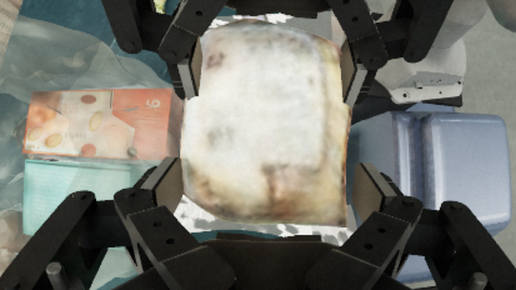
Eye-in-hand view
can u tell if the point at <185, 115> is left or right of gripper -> The point at <185, 115>? left.
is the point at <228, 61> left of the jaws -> Yes.
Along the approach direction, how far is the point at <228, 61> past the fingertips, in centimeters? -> Looks like 1.6 centimeters.
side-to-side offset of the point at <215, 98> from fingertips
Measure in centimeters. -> Approximately 2.6 centimeters to the left.
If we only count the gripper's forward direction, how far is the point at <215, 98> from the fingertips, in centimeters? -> That'd be 0.8 centimeters.
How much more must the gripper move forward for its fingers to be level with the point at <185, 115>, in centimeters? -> That'd be 1.0 centimeters.
